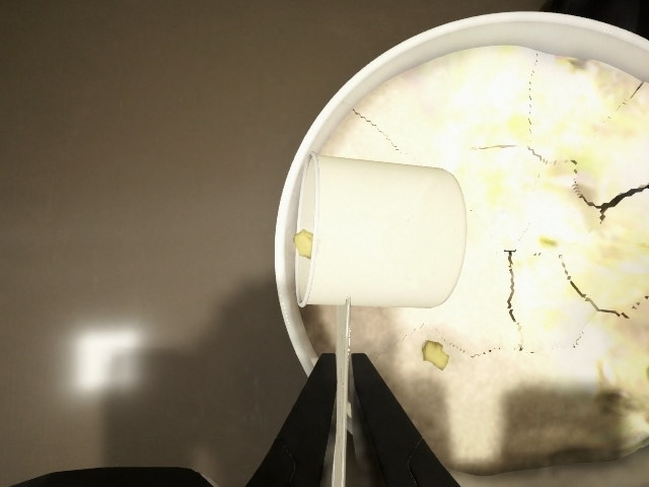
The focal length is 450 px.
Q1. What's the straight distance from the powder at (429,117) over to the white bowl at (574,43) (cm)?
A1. The distance is about 5.7 cm.

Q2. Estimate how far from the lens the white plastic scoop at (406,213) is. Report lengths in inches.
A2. Close to 4.8 in.

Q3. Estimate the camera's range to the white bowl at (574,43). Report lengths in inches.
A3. Maybe 6.4 in.

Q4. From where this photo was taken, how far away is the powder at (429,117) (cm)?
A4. The depth is 16.9 cm.

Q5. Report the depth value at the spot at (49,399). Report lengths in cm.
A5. 22.0 cm, roughly.

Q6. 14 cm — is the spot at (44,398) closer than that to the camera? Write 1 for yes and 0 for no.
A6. 0

